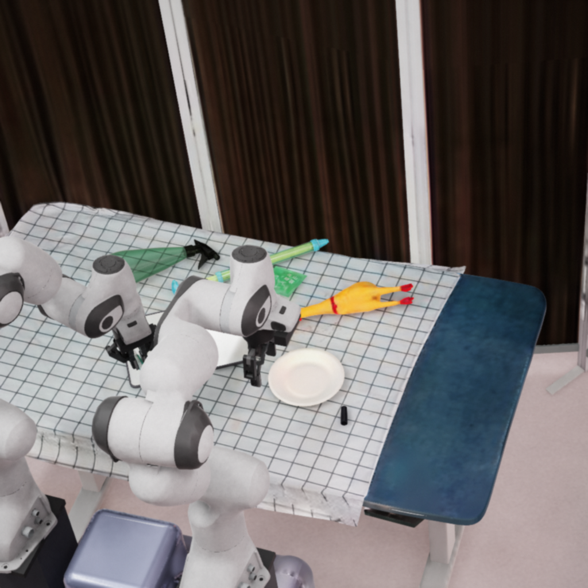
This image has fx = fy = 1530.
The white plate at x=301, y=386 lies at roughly 11.7 feet from the camera.
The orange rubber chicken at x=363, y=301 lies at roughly 12.0 feet from the camera.
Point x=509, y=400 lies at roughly 11.4 feet from the camera.
